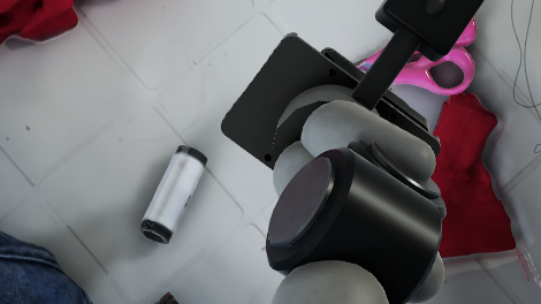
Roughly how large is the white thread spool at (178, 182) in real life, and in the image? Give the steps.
True size ≈ 6.0 cm
Endpoints: (151, 240), (195, 148)
Size in the image = sqrt((195 - 151)^2 + (240 - 148)^2) = 102 px
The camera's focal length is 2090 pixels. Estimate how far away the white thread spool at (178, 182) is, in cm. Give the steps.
Distance = focal length * true size / size in the image = 2090 * 6.0 / 102 = 122.9 cm
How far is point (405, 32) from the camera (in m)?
1.07
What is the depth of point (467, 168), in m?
1.31
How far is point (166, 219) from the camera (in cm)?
122.2
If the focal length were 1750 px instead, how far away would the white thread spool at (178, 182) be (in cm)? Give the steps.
Distance = focal length * true size / size in the image = 1750 * 6.0 / 102 = 102.9 cm
